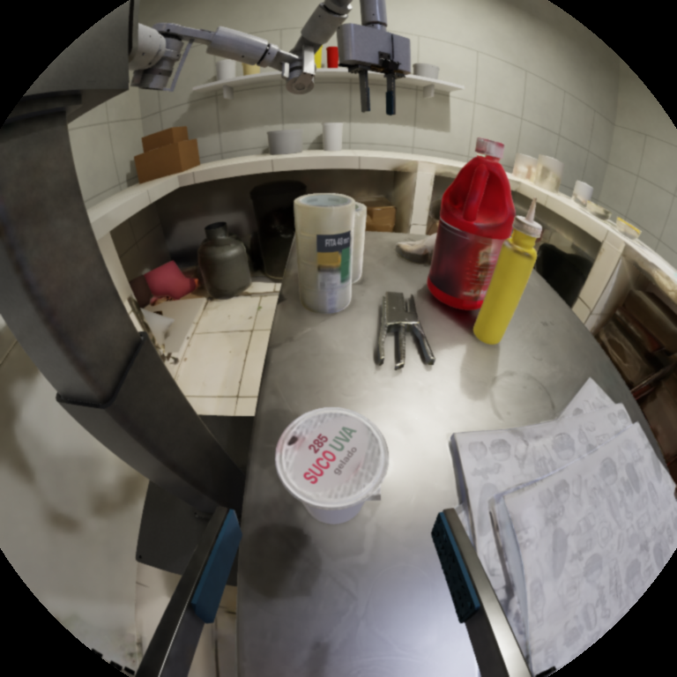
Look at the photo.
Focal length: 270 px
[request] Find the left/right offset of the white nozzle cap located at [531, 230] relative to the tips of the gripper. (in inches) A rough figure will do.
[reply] right by 10 inches
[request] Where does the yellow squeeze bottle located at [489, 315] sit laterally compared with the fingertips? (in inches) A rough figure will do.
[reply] right by 9 inches
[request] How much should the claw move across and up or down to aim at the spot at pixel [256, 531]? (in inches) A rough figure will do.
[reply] left by 3 inches, down by 5 inches
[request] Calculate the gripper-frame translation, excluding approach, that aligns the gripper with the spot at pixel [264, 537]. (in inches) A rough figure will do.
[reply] left by 3 inches, down by 5 inches
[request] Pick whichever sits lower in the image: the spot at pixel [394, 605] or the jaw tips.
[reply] the spot at pixel [394, 605]
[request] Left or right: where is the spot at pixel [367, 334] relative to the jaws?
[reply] right
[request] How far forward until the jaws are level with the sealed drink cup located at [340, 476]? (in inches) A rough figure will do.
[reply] 2 inches
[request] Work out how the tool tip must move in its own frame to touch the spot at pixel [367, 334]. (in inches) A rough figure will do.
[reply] right by 2 inches, up by 1 inch, forward by 13 inches
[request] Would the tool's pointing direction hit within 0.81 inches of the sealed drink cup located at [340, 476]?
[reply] yes
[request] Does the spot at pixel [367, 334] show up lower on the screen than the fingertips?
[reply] no
